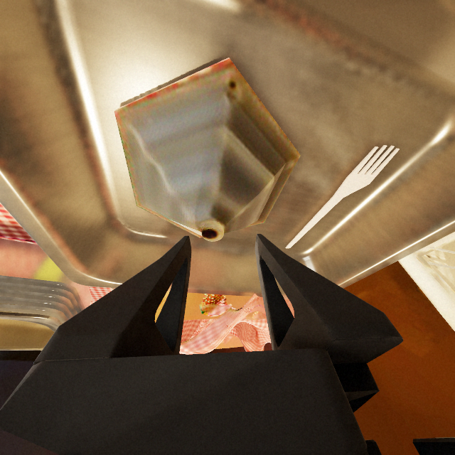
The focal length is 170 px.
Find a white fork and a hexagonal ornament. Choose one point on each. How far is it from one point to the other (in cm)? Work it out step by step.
White fork: at (360, 180), depth ~ 16.5 cm
Hexagonal ornament: at (201, 125), depth ~ 10.9 cm
Gap in the image plane ~ 14.6 cm
Depth gap = 16.5 - 10.9 = 5.6 cm
Distance = sqrt(gap in the image plane**2 + depth gap**2) = sqrt(14.6**2 + 5.6**2) = 15.6 cm
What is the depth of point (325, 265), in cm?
24.0
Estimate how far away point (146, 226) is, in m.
0.210
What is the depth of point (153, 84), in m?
0.110
